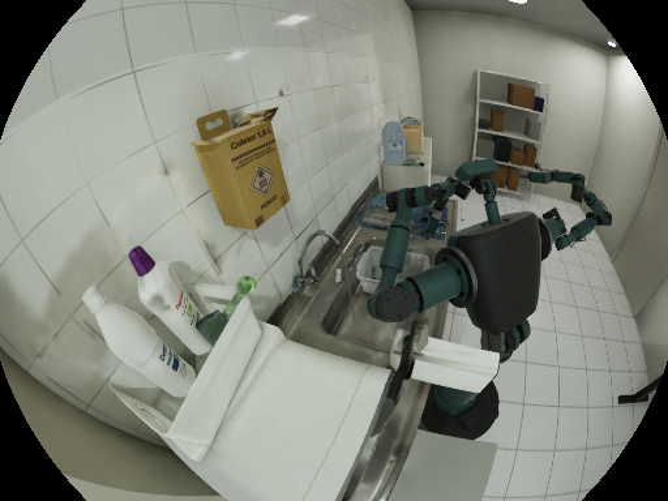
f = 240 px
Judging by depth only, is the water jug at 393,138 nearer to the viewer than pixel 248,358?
no
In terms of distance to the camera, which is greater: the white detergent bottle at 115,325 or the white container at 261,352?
the white container
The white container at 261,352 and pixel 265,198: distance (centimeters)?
31.5 cm
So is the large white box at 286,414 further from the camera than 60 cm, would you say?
no
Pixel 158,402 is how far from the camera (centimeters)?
30.4 cm
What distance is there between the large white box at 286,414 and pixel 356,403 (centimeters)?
10.7 cm
